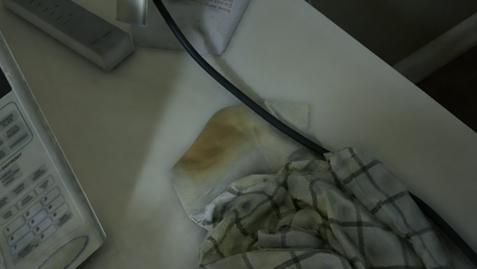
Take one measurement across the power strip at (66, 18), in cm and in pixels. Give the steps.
Real size ~ 5.0 cm
Edge pixels: (54, 37), (76, 3)
Size in pixels = sqrt((76 - 54)**2 + (37 - 3)**2) = 40 px
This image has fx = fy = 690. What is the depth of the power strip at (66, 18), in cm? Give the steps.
Distance = focal length * real size / size in pixels = 690 * 5.0 / 40 = 86.2 cm
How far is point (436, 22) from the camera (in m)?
1.733
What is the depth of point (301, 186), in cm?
64.7
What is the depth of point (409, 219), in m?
0.617
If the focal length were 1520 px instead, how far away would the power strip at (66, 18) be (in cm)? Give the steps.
Distance = focal length * real size / size in pixels = 1520 * 5.0 / 40 = 190.0 cm
